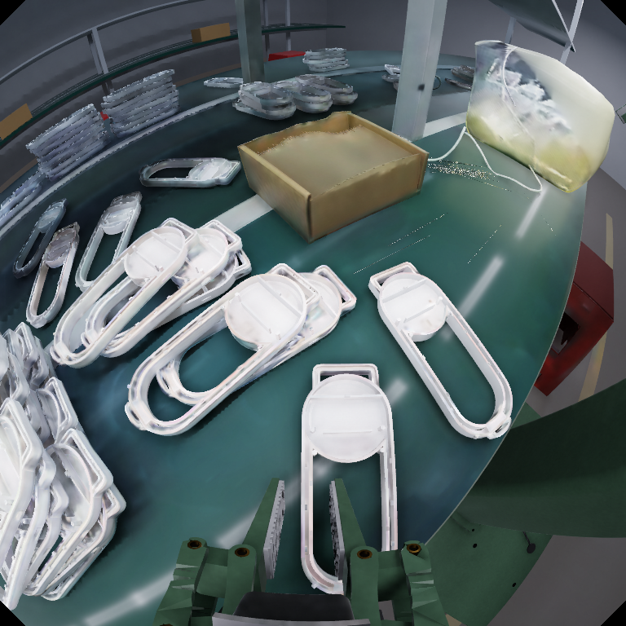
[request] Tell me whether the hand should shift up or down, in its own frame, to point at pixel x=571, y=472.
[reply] It's down.
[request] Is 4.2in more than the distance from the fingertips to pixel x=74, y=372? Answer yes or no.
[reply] no
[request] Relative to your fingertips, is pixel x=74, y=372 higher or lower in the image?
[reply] Pixel x=74, y=372 is higher in the image.
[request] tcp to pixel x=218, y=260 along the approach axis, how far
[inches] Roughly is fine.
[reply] Roughly 3in.
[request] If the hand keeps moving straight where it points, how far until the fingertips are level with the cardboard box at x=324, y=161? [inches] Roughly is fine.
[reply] 5in or so.
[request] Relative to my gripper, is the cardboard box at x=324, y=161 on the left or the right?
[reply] Right for the cardboard box at x=324, y=161.
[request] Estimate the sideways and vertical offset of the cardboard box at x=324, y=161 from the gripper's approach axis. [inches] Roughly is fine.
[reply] Move 1in to the right and 11in up.
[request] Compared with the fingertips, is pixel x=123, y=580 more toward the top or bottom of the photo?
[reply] Pixel x=123, y=580 is nearer the bottom of the photo than the fingertips.
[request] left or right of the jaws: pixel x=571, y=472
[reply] That's right.
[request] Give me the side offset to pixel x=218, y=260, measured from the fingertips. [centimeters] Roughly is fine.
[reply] For pixel x=218, y=260: 8cm to the left.
